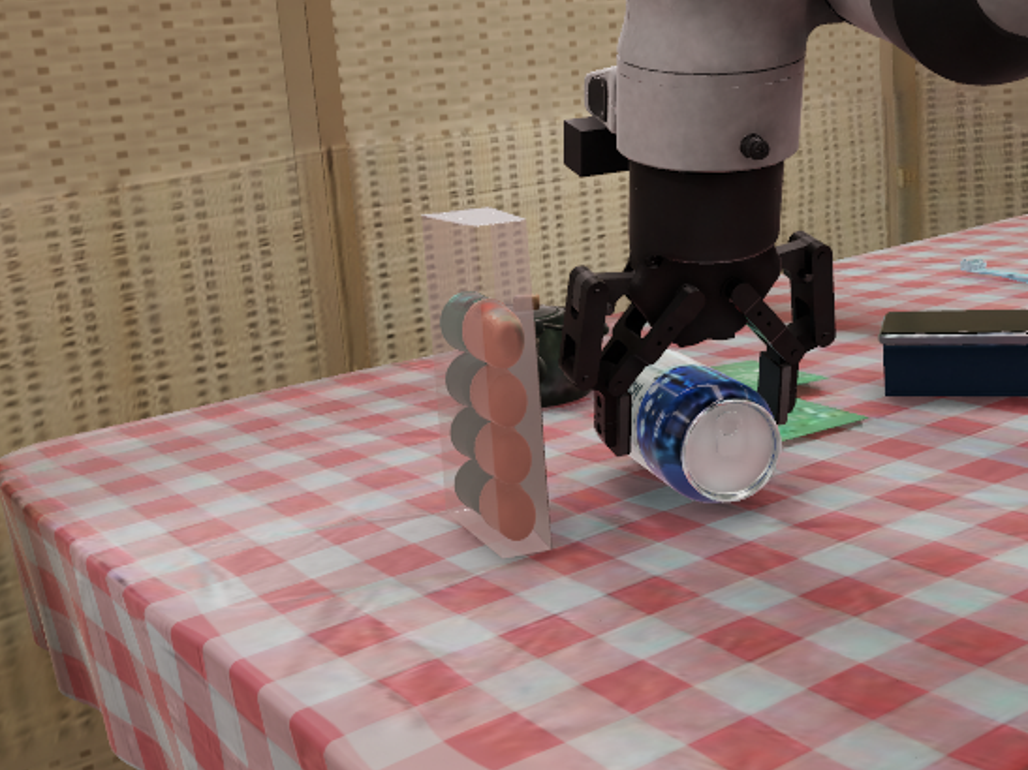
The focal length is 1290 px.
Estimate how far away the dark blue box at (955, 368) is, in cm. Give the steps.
Real span ≈ 3.4 cm
Opposite edges: (955, 343), (955, 395)
Span in pixels = 395 − 343 = 52 px
Distance = focal length × real span ÷ span in pixels = 1290 × 3.4 ÷ 52 = 84.3 cm
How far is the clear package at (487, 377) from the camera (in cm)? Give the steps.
Real span ≈ 17.1 cm
Opposite edges: (473, 208), (502, 557)
Span in pixels = √((502 − 473)² + (557 − 208)²) = 350 px
Distance = focal length × real span ÷ span in pixels = 1290 × 17.1 ÷ 350 = 63.0 cm
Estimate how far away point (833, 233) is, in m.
1.876
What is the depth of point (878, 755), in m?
0.434
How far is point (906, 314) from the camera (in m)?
0.882
